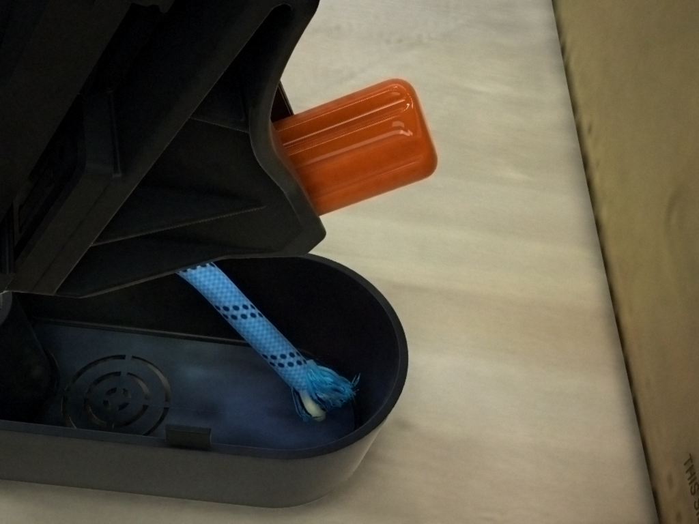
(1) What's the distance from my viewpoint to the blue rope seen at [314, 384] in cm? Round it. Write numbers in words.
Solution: Thirty-four centimetres.
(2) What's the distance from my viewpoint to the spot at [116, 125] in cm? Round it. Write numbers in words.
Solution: Fifteen centimetres.
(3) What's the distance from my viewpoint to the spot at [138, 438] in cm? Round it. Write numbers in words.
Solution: Twenty-eight centimetres.
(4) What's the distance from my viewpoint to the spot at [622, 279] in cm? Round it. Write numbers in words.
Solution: Forty-two centimetres.
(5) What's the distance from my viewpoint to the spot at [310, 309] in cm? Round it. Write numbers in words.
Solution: Thirty-six centimetres.
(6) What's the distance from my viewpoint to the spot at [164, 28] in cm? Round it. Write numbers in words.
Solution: Fourteen centimetres.
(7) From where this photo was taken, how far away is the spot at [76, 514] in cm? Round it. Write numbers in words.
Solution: Thirty-two centimetres.
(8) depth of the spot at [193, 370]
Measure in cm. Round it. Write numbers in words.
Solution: Thirty-seven centimetres.
